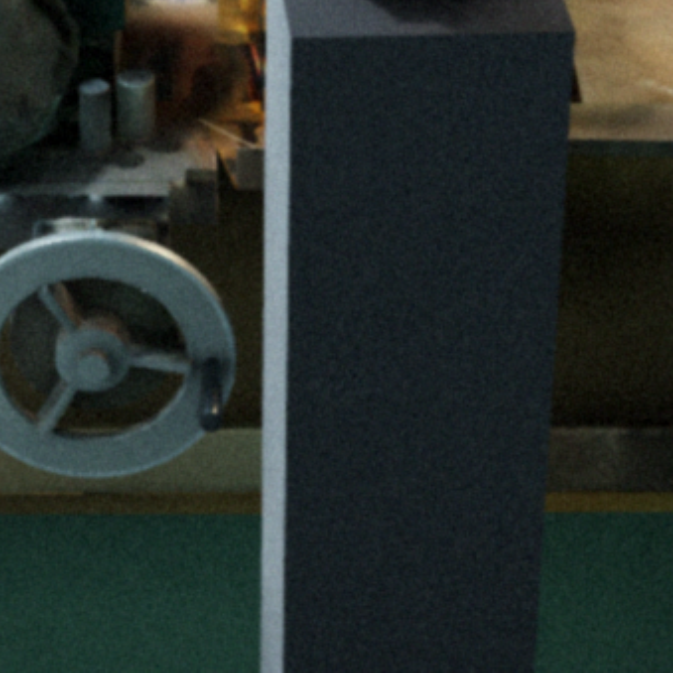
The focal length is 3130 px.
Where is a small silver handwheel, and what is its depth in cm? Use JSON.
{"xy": [62, 328], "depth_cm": 186.1}
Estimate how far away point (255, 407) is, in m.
2.086
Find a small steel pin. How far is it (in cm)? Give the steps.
Location: (90, 130)
Edges: (95, 79), (95, 152)
Size in the image = 152 − 79 = 73 px
Physical size ≈ 4.5 cm
Depth = focal length × physical size / size in the image = 3130 × 4.5 / 73 = 192.9 cm
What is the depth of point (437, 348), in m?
1.621
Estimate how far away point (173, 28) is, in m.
2.083
